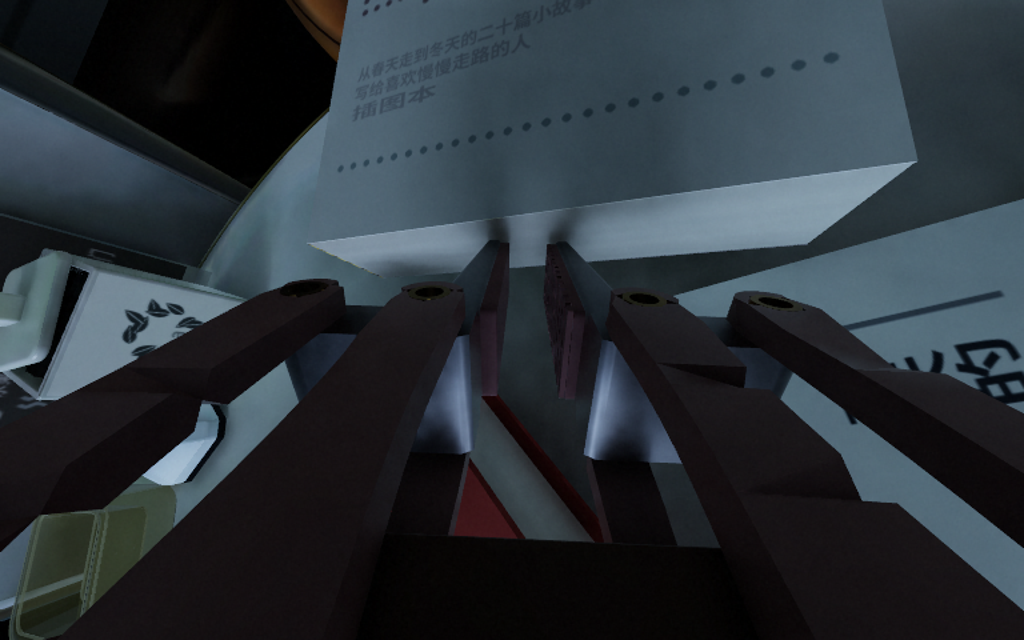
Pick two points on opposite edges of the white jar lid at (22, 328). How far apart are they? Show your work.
True size ≈ 6.0 cm
Edges: (13, 369), (40, 257)
Apparent size = √((40 - 13)² + (369 - 257)²) = 115 px
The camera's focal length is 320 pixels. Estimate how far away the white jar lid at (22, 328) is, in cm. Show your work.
Distance = focal length · true size / apparent size = 320 · 6.0 / 115 = 16.7 cm
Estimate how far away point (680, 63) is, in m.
0.084
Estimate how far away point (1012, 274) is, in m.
0.088
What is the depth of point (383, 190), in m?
0.110
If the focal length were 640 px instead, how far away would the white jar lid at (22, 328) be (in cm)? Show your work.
Distance = focal length · true size / apparent size = 640 · 6.0 / 115 = 33.4 cm
